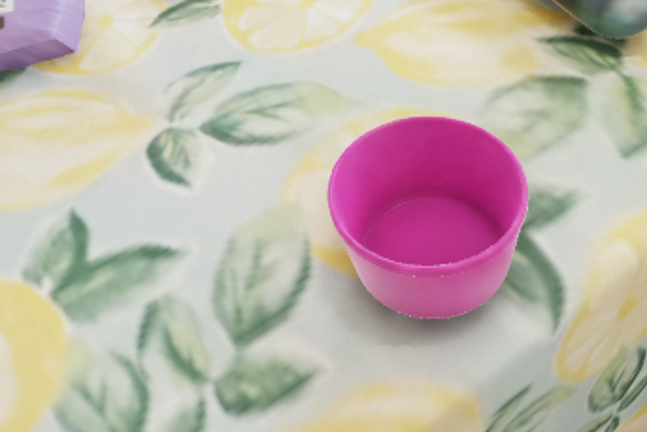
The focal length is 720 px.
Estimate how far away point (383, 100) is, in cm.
28.5
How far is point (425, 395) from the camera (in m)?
0.201
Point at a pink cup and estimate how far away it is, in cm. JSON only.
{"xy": [436, 199], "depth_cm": 24.4}
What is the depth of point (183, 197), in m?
0.260
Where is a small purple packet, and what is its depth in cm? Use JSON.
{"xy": [55, 14], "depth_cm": 32.8}
